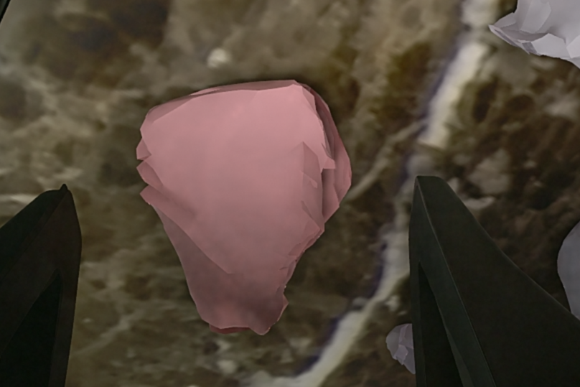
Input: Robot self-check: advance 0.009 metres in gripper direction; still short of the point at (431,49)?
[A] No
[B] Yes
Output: B
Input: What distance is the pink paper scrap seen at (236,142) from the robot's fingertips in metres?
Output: 0.013 metres.
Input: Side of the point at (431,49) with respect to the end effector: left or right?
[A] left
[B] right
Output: B
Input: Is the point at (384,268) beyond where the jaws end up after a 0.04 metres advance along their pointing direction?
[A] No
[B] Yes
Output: A
